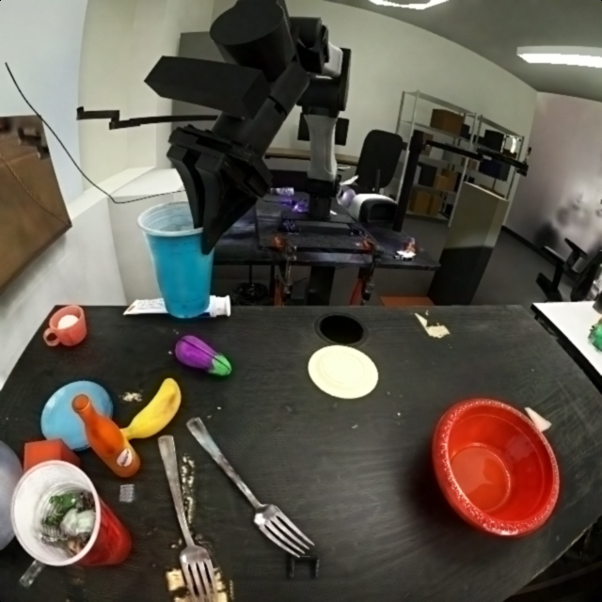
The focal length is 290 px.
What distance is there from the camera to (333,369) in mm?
377

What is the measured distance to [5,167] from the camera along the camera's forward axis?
1.314 feet

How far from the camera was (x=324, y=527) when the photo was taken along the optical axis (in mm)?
212

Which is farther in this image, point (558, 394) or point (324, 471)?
point (558, 394)

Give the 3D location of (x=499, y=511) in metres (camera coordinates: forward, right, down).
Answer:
(0.209, 0.218, 0.230)

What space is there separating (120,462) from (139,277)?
1.307 m

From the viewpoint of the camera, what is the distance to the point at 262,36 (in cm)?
14.0

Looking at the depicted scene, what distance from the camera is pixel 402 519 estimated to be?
219 mm

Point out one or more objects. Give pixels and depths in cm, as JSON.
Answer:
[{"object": "purple eggplant toy", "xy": [220, 366], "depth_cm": 33.9}, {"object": "yellow round disc", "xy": [343, 368], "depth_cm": 38.1}, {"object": "red cup", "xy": [53, 478], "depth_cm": 13.5}, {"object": "blue cup", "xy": [173, 232], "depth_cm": 25.4}, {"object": "red bowl", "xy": [492, 435], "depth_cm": 28.3}, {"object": "white toothpaste tube", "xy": [140, 305], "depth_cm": 42.6}]

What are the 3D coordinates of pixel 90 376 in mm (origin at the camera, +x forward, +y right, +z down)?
(311, -279, 101)

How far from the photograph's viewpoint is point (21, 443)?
0.661 feet

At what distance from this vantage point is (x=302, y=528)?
21.0 centimetres

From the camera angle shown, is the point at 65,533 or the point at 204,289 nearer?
the point at 65,533

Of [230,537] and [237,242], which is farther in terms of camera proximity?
[237,242]

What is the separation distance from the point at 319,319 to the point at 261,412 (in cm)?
20.0

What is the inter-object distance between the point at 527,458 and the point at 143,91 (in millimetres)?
2320

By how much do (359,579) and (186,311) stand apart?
34.0cm

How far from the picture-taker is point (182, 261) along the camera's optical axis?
286mm
